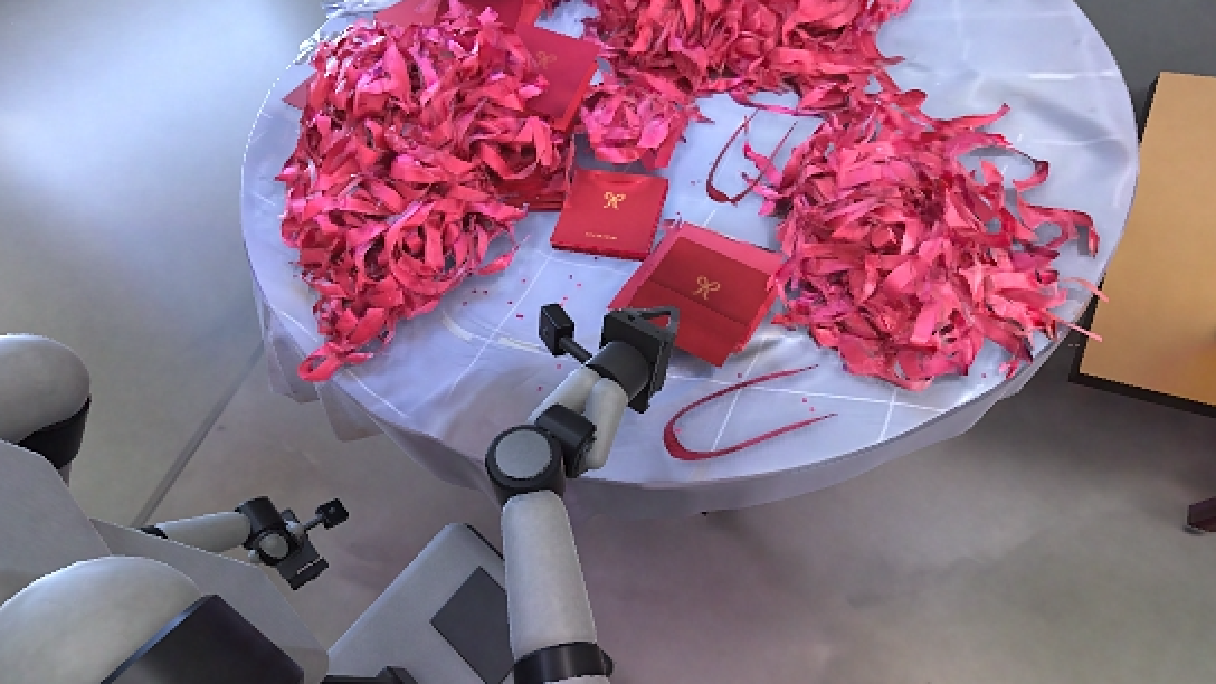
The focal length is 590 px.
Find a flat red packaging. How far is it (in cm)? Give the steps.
Location: (698, 273)
Edges: (657, 267), (746, 326)
Size in the image = √((746 - 657)² + (326 - 267)²) = 107 px
Actual size ≈ 13.7 cm
Distance = focal length · actual size / size in the image = 590 · 13.7 / 107 = 75.5 cm
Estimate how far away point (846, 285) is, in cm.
73.9
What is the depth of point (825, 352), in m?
0.719
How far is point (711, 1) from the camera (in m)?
0.911
